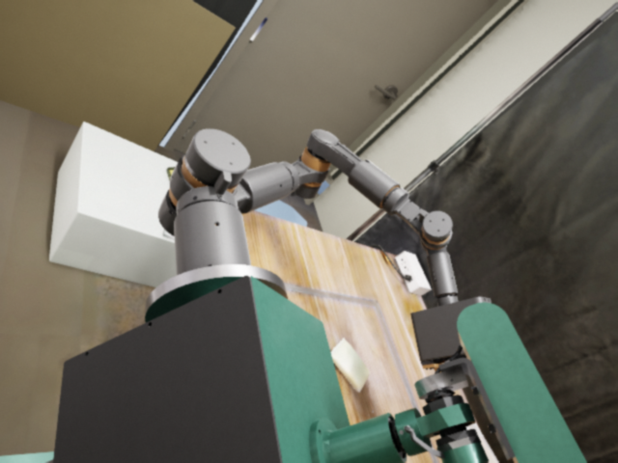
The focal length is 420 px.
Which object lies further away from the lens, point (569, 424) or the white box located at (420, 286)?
the white box located at (420, 286)
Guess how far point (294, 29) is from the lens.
2.0 m
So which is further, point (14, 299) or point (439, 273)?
point (14, 299)
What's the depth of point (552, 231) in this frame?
1.1 m
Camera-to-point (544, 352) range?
1.1 m
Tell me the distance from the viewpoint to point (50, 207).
1.7 m
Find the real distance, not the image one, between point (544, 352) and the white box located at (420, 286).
0.4 m
